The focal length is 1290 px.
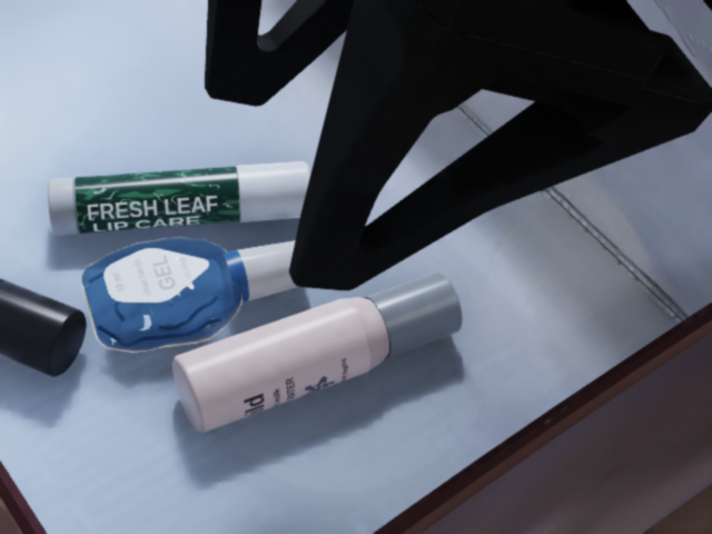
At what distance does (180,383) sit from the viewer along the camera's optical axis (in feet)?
1.022

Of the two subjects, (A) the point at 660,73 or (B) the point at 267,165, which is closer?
(A) the point at 660,73

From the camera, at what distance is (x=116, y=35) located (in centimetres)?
40.2

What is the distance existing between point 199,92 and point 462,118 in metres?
0.079

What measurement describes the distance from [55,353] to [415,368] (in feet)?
0.296

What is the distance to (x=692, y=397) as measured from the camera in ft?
0.818

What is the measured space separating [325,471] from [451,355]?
0.048 metres

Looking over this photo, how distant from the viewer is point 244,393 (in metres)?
0.306

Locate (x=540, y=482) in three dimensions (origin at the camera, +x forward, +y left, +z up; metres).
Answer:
(0.224, -0.032, -0.037)

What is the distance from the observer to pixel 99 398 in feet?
1.049

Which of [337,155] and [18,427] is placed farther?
[18,427]

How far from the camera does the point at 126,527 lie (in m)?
0.299

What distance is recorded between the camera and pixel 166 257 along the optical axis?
0.329 m

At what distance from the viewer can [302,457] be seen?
12.33 inches

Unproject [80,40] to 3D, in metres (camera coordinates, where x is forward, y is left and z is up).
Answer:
(0.400, 0.085, 0.070)

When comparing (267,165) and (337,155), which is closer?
(337,155)

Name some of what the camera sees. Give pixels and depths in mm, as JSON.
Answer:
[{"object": "black lipstick tube", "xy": [48, 343], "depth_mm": 310}, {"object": "pink lotion tube", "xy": [243, 364], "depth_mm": 307}, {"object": "blue hand sanitizer bottle", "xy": [169, 290], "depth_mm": 322}]

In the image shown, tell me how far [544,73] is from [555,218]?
6.92 inches
